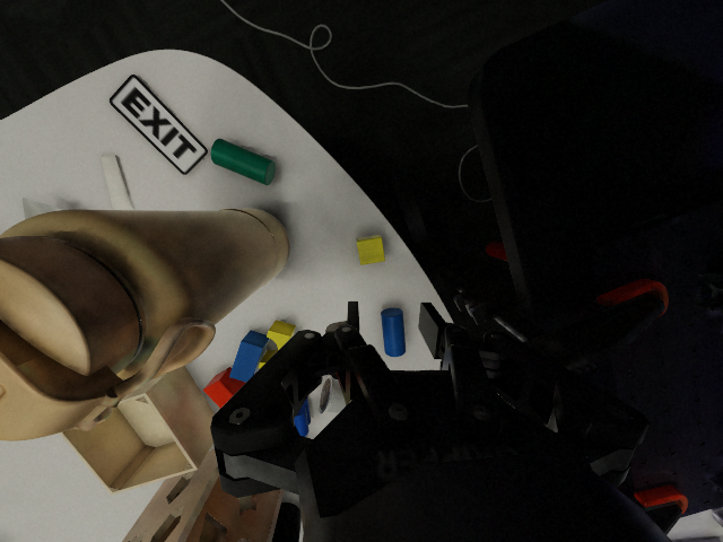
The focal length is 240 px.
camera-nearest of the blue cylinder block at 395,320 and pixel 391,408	pixel 391,408
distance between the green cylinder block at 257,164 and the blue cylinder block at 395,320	24 cm
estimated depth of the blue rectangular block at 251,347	31 cm
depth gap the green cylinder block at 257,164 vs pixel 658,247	9 cm
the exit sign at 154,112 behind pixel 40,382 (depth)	18 cm
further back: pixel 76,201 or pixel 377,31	pixel 377,31
